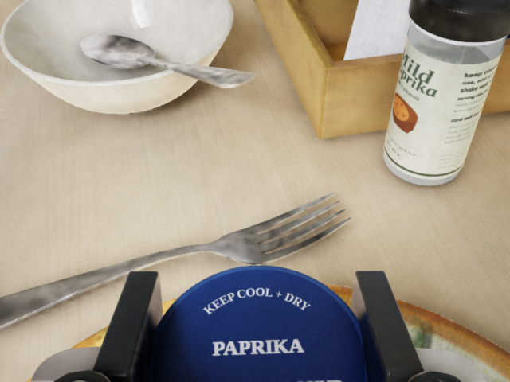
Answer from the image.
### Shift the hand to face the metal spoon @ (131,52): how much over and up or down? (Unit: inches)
Left by 3.4 in, up by 0.5 in.

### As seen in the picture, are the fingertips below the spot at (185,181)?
Yes.

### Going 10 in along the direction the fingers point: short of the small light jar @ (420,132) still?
No.

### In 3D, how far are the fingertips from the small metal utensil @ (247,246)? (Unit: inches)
Roughly 5.9 in.

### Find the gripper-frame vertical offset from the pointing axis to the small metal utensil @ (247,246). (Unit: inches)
Down by 2.4 in.

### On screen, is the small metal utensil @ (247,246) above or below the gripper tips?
Above.

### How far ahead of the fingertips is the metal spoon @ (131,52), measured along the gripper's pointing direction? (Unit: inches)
Roughly 11.0 in.

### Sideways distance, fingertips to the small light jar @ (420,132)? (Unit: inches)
Right by 3.4 in.

